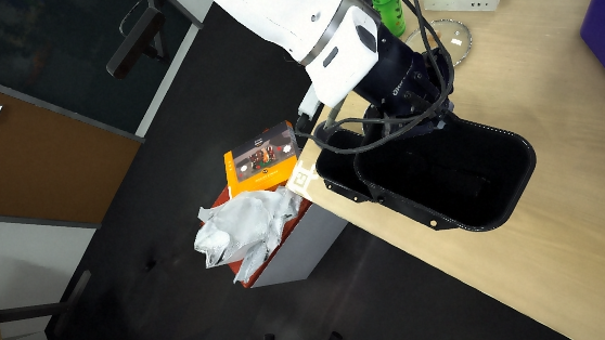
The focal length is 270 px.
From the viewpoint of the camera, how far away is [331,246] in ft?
5.013

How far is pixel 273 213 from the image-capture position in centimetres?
99.3

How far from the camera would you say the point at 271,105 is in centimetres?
200.7

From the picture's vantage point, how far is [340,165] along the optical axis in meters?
0.752

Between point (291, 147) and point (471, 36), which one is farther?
point (291, 147)

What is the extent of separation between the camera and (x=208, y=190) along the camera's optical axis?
208.3 centimetres

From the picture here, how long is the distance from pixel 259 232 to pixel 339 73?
766 mm

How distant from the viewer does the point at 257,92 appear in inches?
83.17

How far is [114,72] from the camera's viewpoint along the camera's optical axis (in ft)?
1.853

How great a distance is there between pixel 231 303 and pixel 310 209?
41.57 inches

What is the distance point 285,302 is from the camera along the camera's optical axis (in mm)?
1565

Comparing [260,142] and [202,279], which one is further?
[202,279]

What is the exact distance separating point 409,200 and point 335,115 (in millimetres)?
150

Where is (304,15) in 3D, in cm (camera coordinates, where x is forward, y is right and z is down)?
(24.9, 0.1, -14.4)

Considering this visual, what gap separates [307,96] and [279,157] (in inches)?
29.21

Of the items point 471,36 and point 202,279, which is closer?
point 471,36

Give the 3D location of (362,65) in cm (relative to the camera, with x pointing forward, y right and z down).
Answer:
(23.1, 5.0, -8.9)
